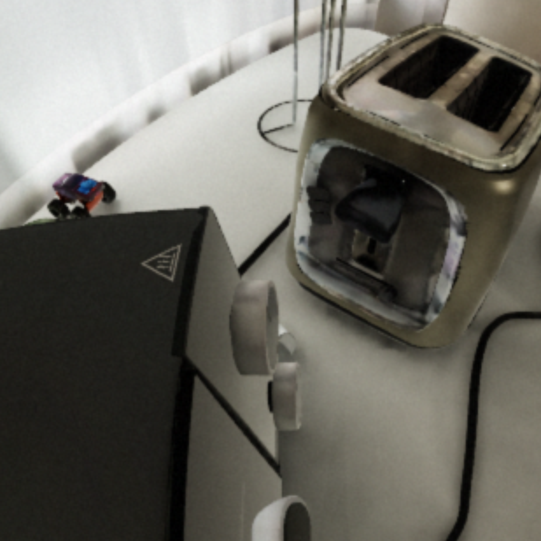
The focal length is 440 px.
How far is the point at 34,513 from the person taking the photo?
0.340ft

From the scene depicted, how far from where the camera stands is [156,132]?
1.815ft

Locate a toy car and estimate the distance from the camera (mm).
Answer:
(91, 191), 426 mm

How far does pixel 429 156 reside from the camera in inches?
8.92

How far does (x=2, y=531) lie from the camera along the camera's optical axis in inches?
3.95

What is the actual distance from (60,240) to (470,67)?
303mm

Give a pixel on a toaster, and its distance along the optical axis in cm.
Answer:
(422,265), 28.6 cm

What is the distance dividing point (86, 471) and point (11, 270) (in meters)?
0.093

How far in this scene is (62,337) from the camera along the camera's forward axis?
139 mm

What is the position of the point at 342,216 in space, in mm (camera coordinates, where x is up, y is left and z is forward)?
(33, -42, 261)

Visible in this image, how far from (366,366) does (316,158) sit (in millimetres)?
172

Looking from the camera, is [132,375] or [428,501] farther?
[428,501]

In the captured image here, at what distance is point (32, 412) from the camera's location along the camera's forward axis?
0.405ft

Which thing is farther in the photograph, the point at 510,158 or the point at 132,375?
the point at 510,158

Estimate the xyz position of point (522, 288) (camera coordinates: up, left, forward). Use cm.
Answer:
(-0.6, -24.9, 38.7)

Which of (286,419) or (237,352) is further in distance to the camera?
(286,419)

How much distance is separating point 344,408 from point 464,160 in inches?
8.08

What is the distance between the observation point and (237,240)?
0.429 meters

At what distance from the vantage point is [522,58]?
317 millimetres
